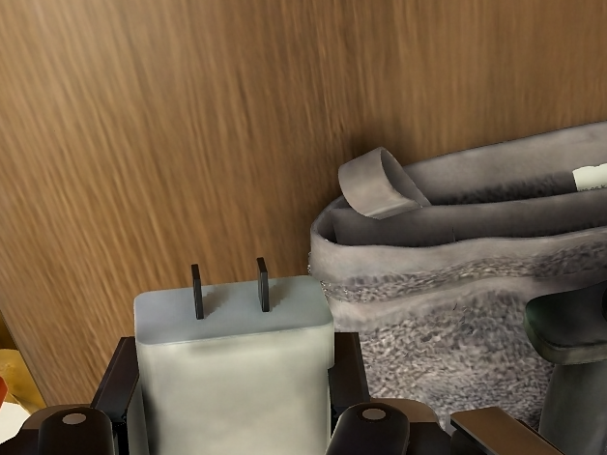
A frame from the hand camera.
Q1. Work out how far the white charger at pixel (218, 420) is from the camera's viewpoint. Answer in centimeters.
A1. 18.5

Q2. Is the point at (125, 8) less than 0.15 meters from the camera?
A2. No

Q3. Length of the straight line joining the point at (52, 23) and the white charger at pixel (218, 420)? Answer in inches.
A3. 6.0

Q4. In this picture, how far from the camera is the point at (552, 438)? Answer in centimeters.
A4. 34.5

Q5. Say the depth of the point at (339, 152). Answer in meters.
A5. 0.319

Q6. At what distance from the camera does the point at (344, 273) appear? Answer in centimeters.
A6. 32.1

